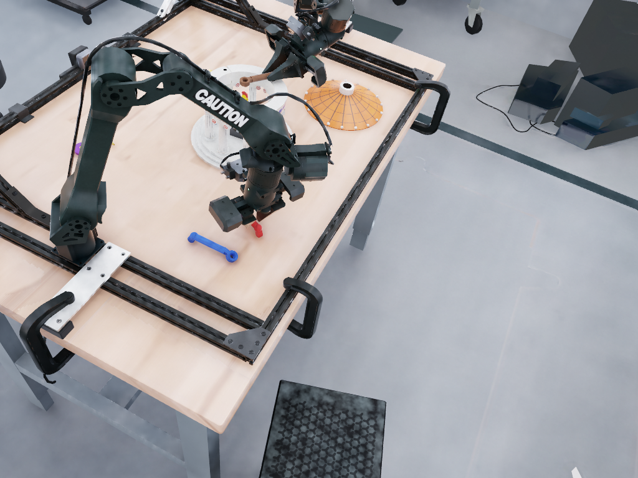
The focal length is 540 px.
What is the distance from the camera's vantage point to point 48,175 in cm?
111.1

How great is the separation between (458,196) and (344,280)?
74.9 cm

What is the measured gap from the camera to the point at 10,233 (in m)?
0.985

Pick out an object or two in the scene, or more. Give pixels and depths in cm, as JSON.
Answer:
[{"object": "blue rafter", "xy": [228, 253], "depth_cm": 102.4}]

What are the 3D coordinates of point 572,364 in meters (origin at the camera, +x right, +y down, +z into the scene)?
(0.920, 0.456, 1.968)

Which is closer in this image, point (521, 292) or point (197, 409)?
point (197, 409)

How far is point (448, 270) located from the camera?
217.5 centimetres

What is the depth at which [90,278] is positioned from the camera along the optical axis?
94.1cm

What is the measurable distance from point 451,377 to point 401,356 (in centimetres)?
18.2

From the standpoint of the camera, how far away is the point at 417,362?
6.194 ft

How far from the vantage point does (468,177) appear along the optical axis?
8.384ft

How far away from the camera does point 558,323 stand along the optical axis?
2.079 metres

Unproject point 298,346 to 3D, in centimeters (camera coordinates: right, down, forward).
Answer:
(-7.2, 37.0, 186.7)

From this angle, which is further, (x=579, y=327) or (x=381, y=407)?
(x=579, y=327)

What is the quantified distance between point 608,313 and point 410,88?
1.322 m

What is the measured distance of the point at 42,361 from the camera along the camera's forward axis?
36.27 inches

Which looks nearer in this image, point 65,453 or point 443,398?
point 65,453

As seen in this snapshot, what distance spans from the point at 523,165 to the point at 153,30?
1.886m
